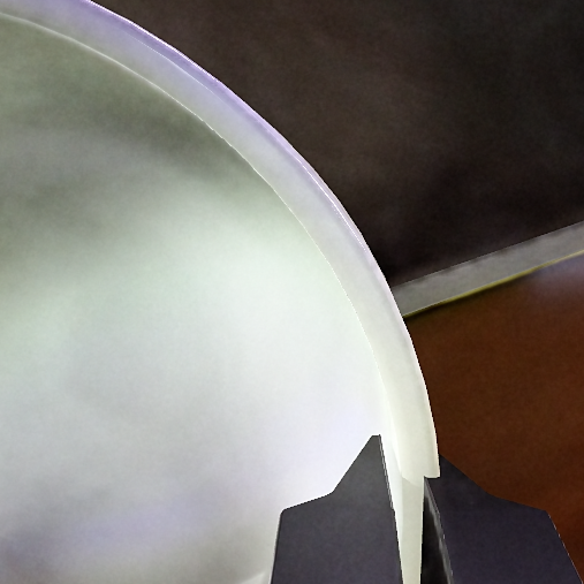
### Would the surface at (505, 358) be more than 13 centimeters from the camera in this shot? (Y/N)
Y

### Tell me if the surface at (214, 100) is farther away than the surface at (190, 211). (Y/N)
N

### How far are the surface at (505, 358) and the surface at (214, 100) from each other? Roughly is fine. Tell me briefly.
I'd say 23 centimeters.

### camera to the surface at (312, 316) distance pls
Roughly is fine. Tell me briefly.
Depth: 14 centimeters.

### how far away is the surface at (250, 217) from the camera in this shot
Roughly is fine. Tell me briefly.
It's 14 centimeters away.

